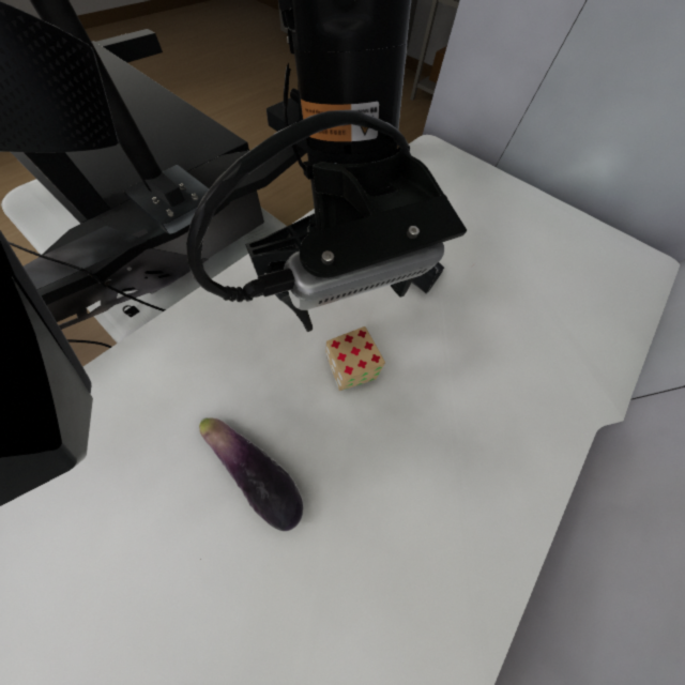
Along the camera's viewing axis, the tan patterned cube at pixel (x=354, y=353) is 32.8 centimetres out.
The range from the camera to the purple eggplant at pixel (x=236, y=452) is 28.8 centimetres.
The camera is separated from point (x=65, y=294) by 39.2 centimetres.
